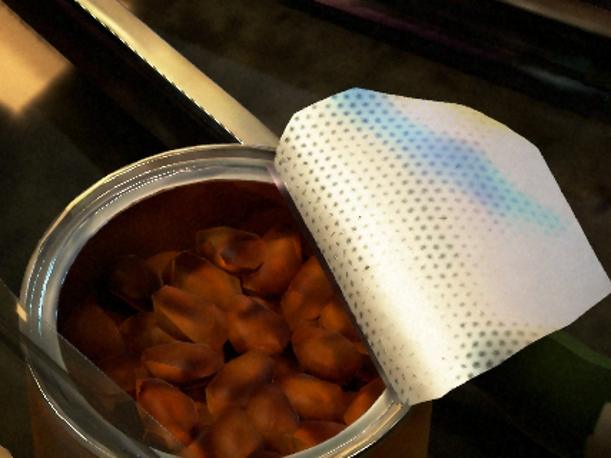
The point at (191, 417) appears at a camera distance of 54.8 centimeters.
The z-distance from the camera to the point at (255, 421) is 54.6 centimeters.
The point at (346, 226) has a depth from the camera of 54.6 centimeters.
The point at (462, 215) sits 54.2 centimeters from the camera.
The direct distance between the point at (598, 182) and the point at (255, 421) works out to 13.4 centimeters.
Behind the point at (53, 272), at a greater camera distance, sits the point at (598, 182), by 9.5 centimeters.
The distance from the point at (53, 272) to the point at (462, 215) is 8.4 centimeters.
